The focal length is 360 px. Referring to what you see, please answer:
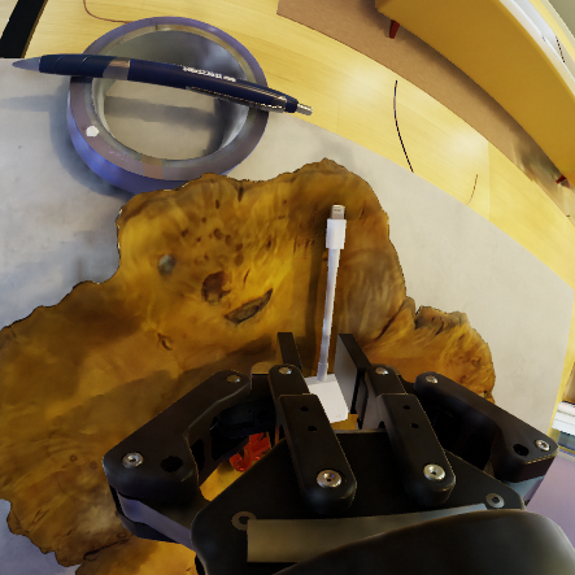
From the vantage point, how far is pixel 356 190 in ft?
0.530

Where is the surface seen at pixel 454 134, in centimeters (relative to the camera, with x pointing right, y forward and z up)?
(76.7, 145.5, 72.2)

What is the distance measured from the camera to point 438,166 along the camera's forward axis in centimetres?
138.4

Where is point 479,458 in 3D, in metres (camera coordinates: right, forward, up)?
(0.070, 0.106, -0.057)

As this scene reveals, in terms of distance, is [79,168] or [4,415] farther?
[79,168]

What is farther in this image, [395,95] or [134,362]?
[395,95]

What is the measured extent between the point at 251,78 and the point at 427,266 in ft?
0.572

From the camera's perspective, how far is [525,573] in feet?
0.087

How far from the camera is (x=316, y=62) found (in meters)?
1.109

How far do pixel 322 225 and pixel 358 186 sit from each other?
0.083 feet

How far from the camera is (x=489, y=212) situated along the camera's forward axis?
1.577 meters

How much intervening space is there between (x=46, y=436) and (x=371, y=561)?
0.443 feet

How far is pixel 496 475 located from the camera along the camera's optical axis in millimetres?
84

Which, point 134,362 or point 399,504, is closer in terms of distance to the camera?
point 399,504

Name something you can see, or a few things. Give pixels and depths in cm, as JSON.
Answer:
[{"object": "dark pen", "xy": [223, 87], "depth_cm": 14.7}]

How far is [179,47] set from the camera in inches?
6.19

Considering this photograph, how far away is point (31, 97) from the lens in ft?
0.441

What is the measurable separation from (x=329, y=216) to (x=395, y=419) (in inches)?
3.98
